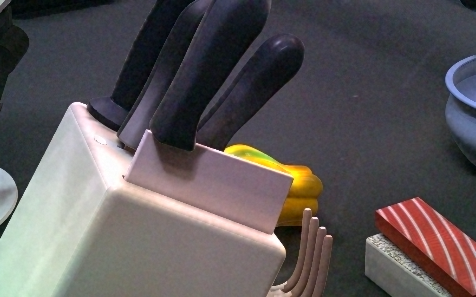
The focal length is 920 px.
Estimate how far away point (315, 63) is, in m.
0.723
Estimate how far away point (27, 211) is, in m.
0.314
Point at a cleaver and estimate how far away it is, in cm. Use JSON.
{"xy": [222, 189], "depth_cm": 28.0}
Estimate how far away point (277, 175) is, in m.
0.285
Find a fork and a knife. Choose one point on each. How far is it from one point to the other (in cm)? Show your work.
Fork: pixel (311, 271), depth ≈ 29.6 cm
Knife: pixel (276, 66), depth ≈ 32.1 cm
Offset in the image plane ≈ 6.9 cm
Depth offset = 32.1 − 29.6 = 2.5 cm
Total distance = √(offset in the image plane² + depth offset²) = √(6.9² + 2.5²) = 7.3 cm
